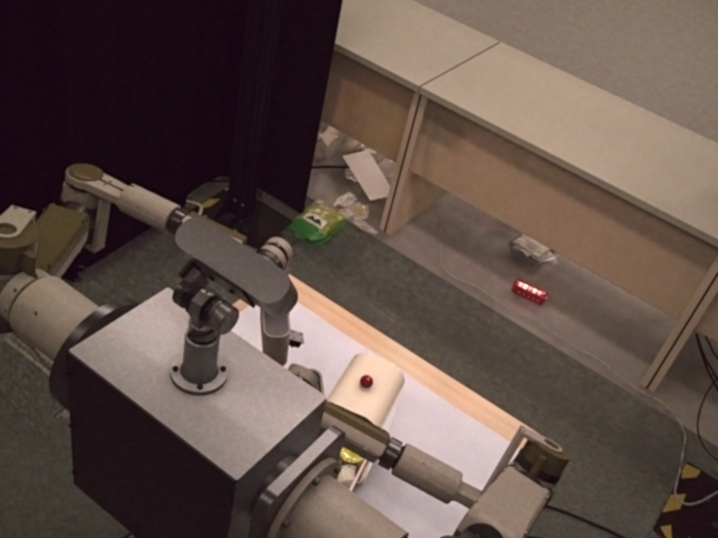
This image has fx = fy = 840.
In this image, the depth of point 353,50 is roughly 10.2 ft.
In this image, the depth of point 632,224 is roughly 9.2 ft.
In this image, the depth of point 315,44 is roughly 9.9 ft.
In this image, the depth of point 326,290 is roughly 10.2 ft.
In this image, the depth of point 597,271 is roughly 9.7 ft.
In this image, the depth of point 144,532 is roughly 3.6 ft.
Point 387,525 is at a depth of 3.1 ft.
